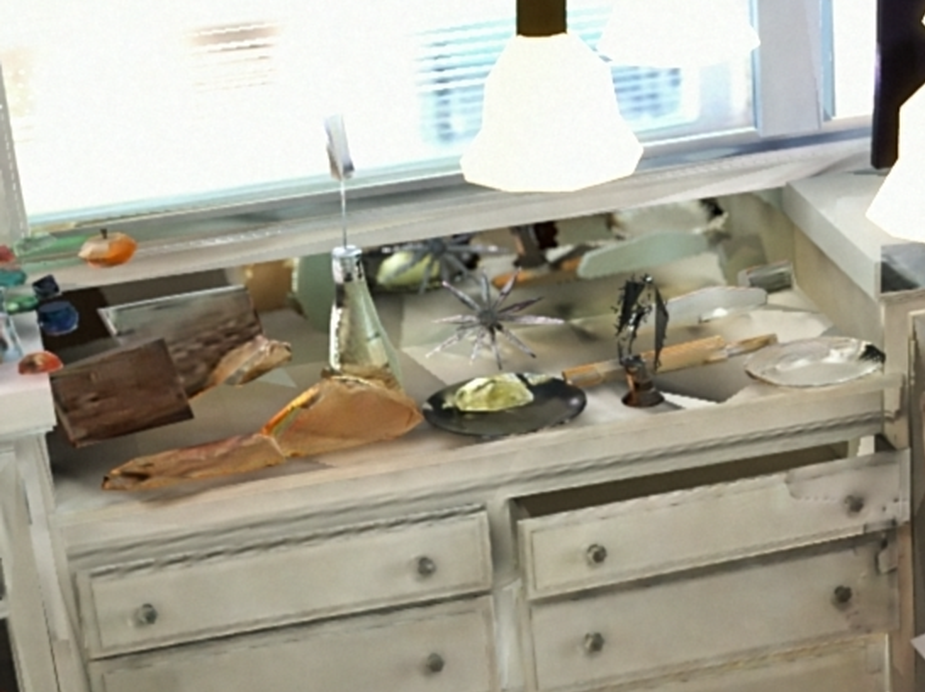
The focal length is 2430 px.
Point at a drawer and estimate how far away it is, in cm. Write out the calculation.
Pixel: (111, 602)
Opposite edges: (83, 615), (490, 543)
Size in pixels = √((490 − 83)² + (615 − 543)²) = 413 px
Physical size ≈ 63.8 cm
Depth = focal length × physical size ÷ size in pixels = 2430 × 63.8 ÷ 413 = 375.4 cm
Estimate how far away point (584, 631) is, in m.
3.966
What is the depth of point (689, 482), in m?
4.174
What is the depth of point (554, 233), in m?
4.167
